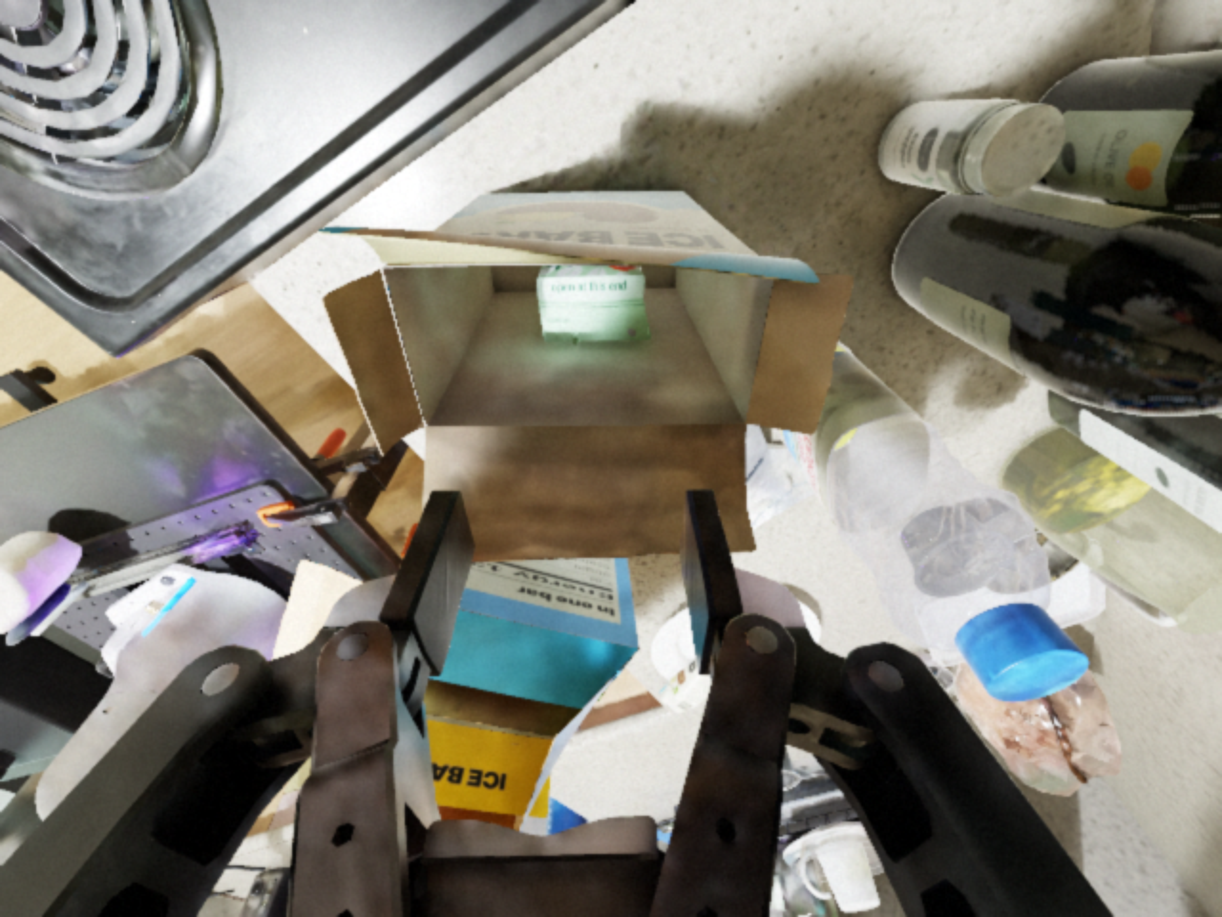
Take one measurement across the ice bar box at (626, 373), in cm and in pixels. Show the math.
Real span: about 17.5 cm
Opposite edges: (353, 381), (832, 368)
Span in pixels = sqrt((832 - 353)^2 + (381 - 368)^2) = 479 px
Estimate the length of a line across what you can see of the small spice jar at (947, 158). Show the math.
Real span: about 5.2 cm
Opposite edges: (947, 101), (947, 192)
Span in pixels = 192 - 101 = 91 px
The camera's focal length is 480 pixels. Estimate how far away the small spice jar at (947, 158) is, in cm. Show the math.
Depth = focal length * real span / span in pixels = 480 * 5.2 / 91 = 27.4 cm
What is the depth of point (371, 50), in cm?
25.5
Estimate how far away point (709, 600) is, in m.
0.093
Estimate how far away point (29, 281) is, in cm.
30.5
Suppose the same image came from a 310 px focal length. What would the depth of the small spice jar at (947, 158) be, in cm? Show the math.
Depth = focal length * real span / span in pixels = 310 * 5.2 / 91 = 17.7 cm
